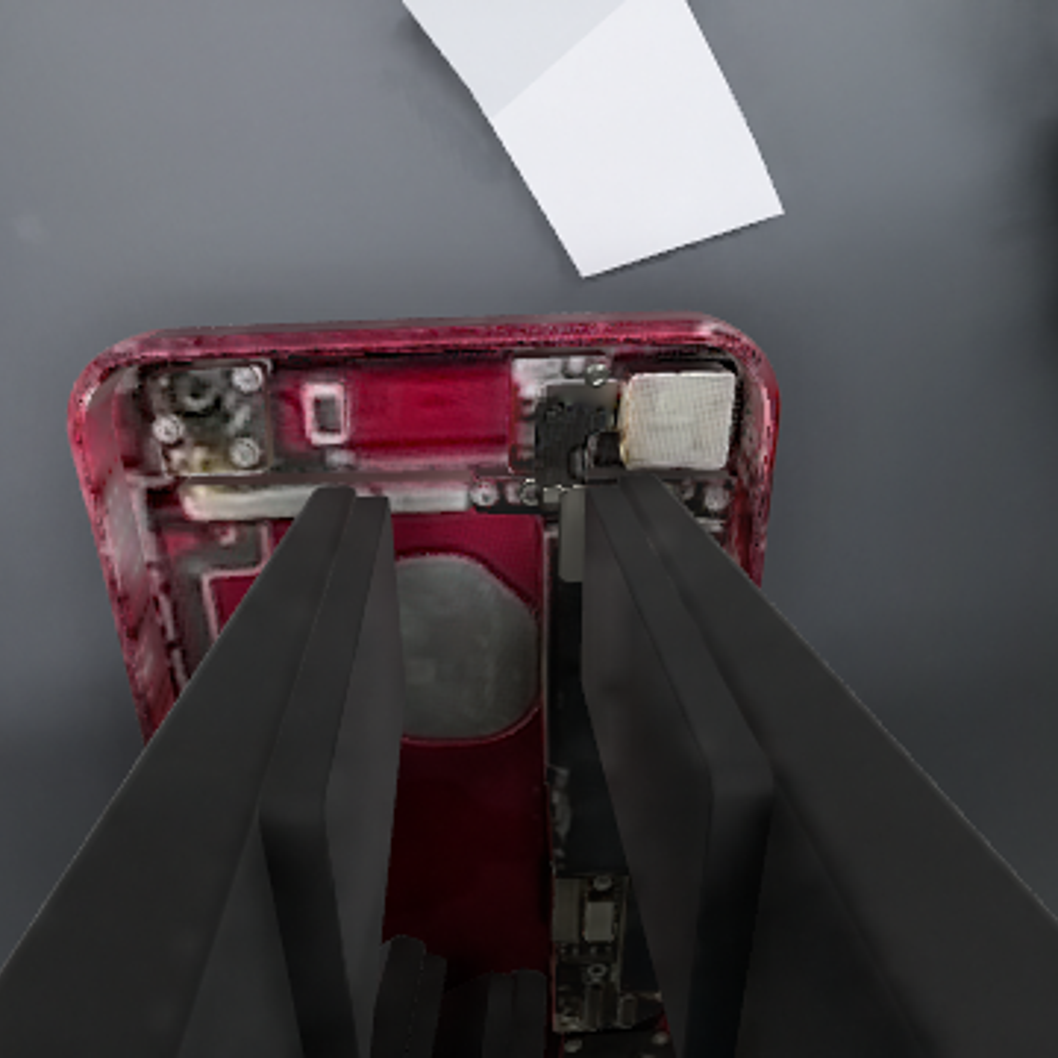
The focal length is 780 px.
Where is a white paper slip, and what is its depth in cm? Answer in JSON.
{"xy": [645, 95], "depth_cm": 6.6}
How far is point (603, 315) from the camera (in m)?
0.071
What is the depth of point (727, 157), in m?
0.068
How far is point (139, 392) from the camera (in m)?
0.074
